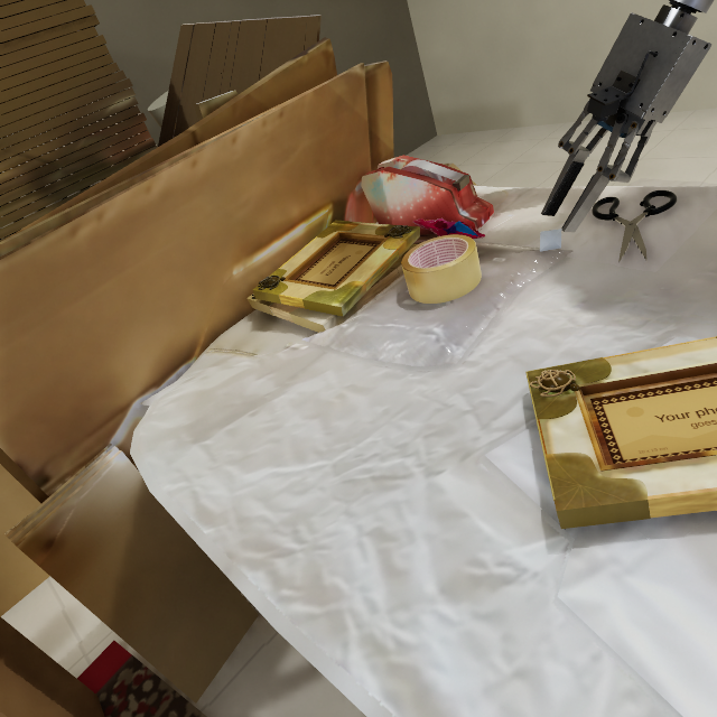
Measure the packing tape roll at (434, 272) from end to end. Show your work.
Physical span ≈ 9.4 cm
Opposite edges: (405, 278), (479, 260)
Span in pixels = √((479 - 405)² + (278 - 260)²) = 76 px
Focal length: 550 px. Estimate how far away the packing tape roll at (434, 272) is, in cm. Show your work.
Depth = focal length · physical span / span in pixels = 550 · 9.4 / 76 = 68.0 cm
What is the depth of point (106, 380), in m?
0.75
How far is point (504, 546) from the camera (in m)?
0.41
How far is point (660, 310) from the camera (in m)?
0.57
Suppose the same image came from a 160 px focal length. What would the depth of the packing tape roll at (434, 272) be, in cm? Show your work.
Depth = focal length · physical span / span in pixels = 160 · 9.4 / 76 = 19.8 cm
